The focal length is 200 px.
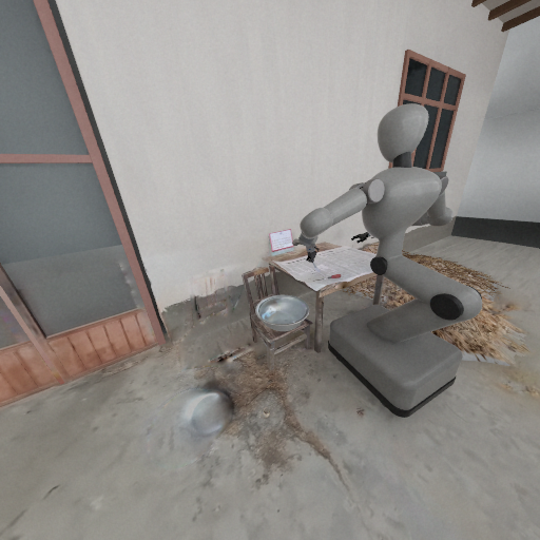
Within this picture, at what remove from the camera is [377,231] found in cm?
101.3

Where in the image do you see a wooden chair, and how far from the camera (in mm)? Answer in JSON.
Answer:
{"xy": [266, 332], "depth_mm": 1324}

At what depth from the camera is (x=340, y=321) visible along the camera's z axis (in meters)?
1.37

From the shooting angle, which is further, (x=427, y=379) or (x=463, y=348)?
(x=463, y=348)

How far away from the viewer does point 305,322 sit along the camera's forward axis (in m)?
1.42

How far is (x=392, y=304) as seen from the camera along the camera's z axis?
196.2 centimetres

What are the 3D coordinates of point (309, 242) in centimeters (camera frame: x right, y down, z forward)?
(19.8, -14.0, 101.3)

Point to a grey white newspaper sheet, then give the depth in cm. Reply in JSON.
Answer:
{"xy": [350, 256], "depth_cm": 167.7}

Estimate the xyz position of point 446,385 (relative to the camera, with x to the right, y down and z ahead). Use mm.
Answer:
(951, 622, 1091)

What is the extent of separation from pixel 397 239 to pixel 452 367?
2.378ft

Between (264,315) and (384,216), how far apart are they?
0.96 m

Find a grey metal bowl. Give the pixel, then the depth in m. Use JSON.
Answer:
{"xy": [274, 312], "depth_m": 1.522}

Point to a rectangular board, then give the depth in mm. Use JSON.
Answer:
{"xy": [280, 238], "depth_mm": 1847}

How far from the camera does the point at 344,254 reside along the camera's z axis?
1.74 meters

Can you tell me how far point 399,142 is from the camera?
88.1 centimetres

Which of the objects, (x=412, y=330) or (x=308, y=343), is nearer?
(x=412, y=330)

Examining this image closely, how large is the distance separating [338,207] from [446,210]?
0.86m

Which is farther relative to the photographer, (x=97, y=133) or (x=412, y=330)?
(x=97, y=133)

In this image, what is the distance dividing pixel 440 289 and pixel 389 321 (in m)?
0.33

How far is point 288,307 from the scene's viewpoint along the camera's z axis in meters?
1.54

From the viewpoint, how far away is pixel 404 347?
1.12 meters
